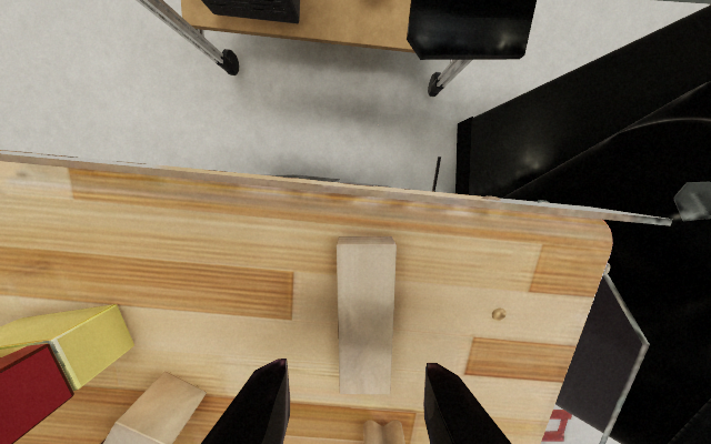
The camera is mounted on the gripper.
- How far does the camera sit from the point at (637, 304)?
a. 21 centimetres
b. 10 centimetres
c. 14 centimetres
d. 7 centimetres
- a
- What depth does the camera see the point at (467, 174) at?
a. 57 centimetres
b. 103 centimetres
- a
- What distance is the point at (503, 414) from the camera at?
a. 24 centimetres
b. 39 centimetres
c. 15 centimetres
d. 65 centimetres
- c
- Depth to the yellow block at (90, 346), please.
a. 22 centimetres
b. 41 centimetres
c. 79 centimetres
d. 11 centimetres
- d
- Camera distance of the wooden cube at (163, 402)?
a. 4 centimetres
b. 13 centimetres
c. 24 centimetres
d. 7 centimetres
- b
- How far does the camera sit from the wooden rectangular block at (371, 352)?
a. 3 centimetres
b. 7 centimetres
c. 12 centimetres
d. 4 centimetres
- c
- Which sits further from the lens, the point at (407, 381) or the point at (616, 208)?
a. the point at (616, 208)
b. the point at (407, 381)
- a
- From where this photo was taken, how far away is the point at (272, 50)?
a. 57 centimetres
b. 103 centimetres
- a
